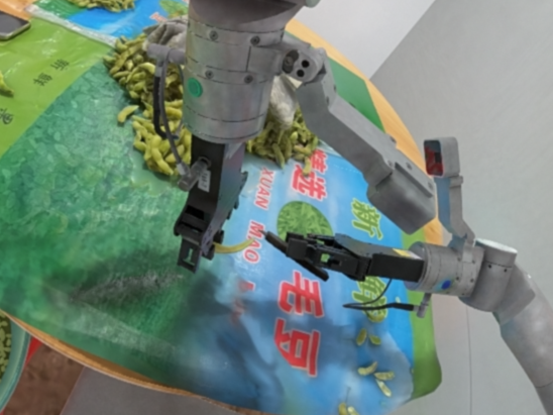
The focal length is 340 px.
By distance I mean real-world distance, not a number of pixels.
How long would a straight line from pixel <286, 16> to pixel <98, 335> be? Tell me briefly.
Roughly 301 millimetres.
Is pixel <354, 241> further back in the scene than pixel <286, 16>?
Yep.
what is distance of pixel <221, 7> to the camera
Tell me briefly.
Pixel <221, 7> sits about 154 millimetres away.
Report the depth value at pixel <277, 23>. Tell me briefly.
Pixel <277, 23> sits about 159 millimetres away.
